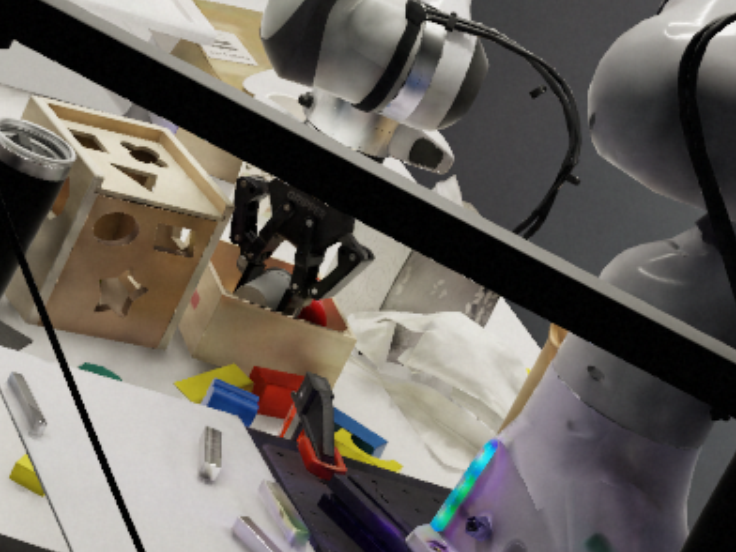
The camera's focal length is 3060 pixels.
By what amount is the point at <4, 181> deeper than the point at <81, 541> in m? Approximately 0.60 m.
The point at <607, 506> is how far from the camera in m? Approximately 1.90 m.
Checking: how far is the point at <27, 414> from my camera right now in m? Approximately 1.92 m.
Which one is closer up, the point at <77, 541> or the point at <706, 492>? The point at <77, 541>.
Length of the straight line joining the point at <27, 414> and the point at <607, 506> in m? Approximately 0.37 m.
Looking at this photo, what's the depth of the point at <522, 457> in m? Approximately 1.93 m.
